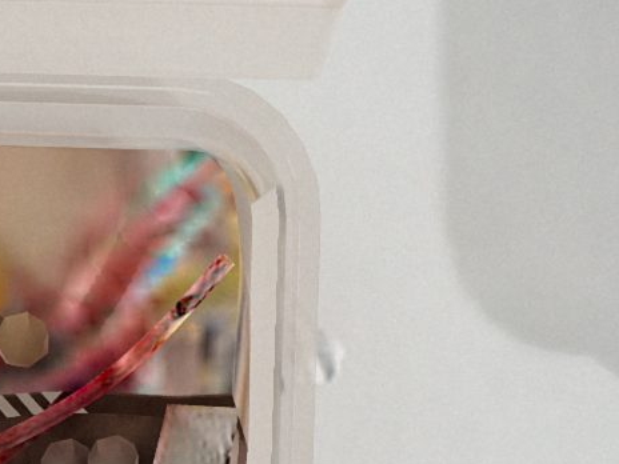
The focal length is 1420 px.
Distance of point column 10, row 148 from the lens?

162 mm

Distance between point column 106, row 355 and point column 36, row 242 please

16 mm

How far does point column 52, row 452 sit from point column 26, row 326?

16 mm

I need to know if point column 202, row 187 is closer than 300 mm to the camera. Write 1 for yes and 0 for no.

1

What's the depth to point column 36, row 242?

157 mm

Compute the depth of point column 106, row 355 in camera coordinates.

152 mm

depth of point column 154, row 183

161 mm

